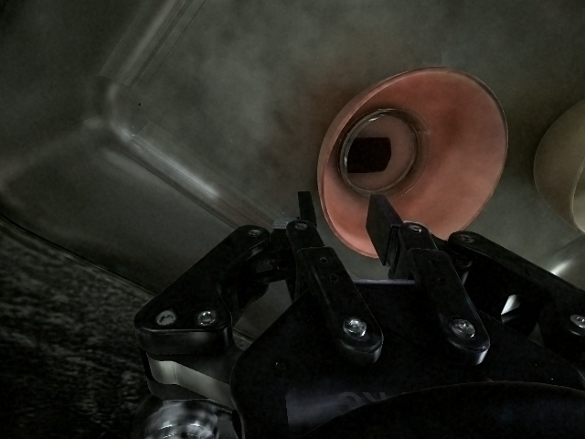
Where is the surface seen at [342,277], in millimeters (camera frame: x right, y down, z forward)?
(14, 17, 89)

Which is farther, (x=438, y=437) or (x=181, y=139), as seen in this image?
(x=181, y=139)

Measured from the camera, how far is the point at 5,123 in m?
0.136

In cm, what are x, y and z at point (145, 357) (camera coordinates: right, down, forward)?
(-4.0, 3.7, 8.5)

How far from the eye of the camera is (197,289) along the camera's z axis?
8.9cm

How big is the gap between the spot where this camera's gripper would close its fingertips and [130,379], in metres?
0.153

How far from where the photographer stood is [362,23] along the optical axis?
0.816 ft

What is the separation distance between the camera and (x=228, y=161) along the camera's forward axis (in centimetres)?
27.6

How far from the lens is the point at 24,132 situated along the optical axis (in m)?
0.149

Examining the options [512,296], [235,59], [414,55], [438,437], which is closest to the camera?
[438,437]

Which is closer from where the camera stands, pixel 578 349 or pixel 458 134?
pixel 578 349

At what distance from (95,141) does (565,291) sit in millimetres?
257

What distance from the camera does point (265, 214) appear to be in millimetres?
305

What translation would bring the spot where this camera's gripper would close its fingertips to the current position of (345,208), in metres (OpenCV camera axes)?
(0.025, -0.004, 0.122)

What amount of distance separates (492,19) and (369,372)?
321 millimetres

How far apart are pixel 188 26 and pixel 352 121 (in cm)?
14.7

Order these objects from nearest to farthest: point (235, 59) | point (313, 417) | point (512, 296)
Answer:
point (313, 417) → point (512, 296) → point (235, 59)

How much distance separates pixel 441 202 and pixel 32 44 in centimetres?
29.8

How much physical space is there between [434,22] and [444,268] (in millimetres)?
251

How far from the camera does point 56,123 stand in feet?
0.572

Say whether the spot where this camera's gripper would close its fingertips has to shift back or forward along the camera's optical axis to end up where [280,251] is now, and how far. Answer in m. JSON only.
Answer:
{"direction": "back", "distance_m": 0.051}

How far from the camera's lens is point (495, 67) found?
0.285 meters

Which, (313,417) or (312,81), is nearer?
(313,417)

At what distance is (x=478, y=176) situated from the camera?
26.5 cm

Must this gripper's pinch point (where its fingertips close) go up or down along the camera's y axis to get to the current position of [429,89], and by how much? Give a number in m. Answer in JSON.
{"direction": "up", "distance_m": 0.098}

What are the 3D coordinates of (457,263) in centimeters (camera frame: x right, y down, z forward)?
(6.4, 1.7, 12.1)
